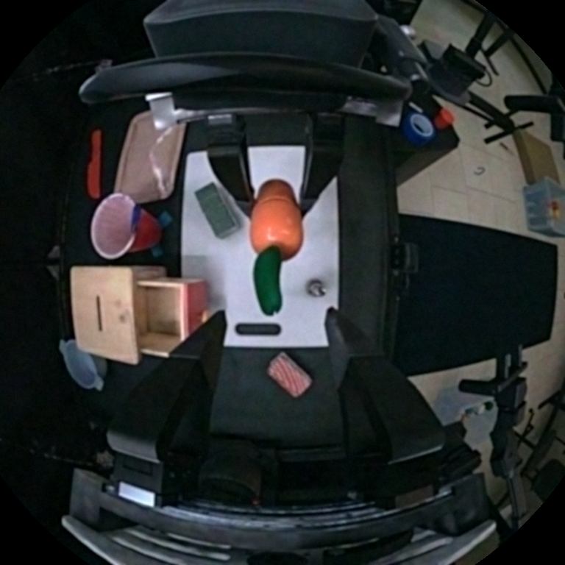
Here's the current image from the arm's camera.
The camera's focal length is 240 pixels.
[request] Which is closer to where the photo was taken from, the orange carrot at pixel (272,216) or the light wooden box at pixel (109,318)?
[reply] The orange carrot.
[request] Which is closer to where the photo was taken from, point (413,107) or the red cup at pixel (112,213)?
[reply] The red cup at pixel (112,213).
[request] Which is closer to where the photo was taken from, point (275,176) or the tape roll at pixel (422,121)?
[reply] Point (275,176).
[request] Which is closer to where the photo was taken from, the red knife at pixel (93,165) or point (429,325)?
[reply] The red knife at pixel (93,165).
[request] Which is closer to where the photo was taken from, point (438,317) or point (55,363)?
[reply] Point (55,363).
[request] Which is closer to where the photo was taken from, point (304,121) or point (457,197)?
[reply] Point (304,121).
